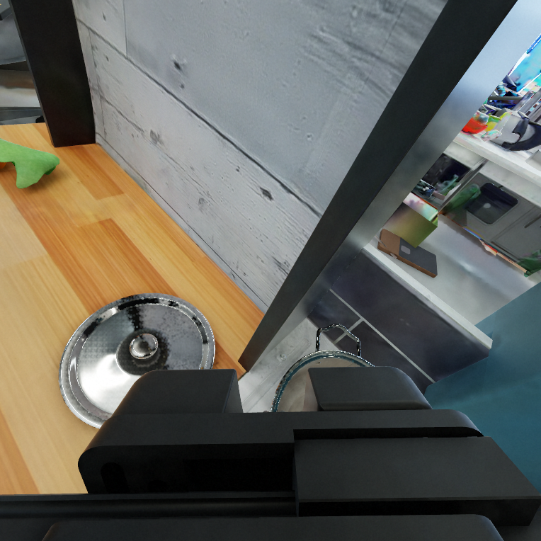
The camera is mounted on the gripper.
Operator: In this picture, how far from the camera is the green plush located at (29, 169)?
Robot: 237 mm
Operator: Which is farther from the spot the photo was taken from, pixel (219, 351) or pixel (333, 30)?
Robot: Pixel (219, 351)
Operator: Looking at this photo, what's the depth of pixel (181, 161)?
Robot: 220 mm
Operator: Is pixel (84, 88) less than 100 mm from the camera?
Robot: No
Operator: For this image, determine the depth of pixel (57, 471).
Robot: 134 mm
Operator: How far off is pixel (219, 351) from the green plush located at (29, 169)?
Robot: 251 mm
Operator: Would you say pixel (177, 285) sits under 100 mm away from the camera?
Robot: No
Operator: dist pixel (84, 88) to pixel (57, 471)?
Robot: 350 mm
